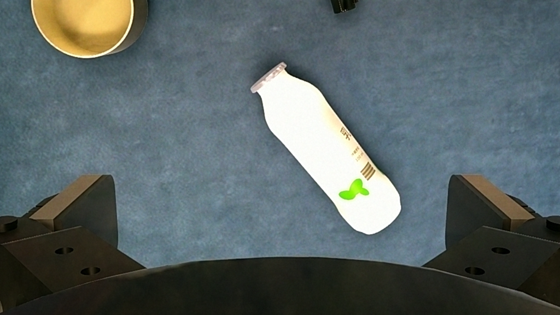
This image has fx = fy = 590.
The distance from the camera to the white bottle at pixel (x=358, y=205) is 36.2 centimetres.
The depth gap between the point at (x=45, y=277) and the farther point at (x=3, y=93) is 30.9 centimetres.
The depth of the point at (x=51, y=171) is 39.7 centimetres.
